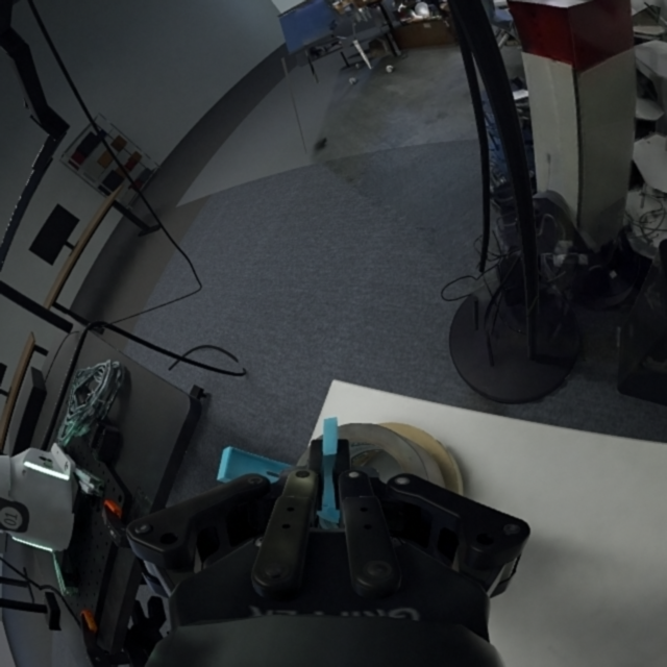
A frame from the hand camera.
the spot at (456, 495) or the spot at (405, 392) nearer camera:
the spot at (456, 495)
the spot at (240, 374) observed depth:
1392 mm
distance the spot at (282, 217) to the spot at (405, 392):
1360 mm
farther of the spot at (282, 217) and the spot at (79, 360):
the spot at (282, 217)
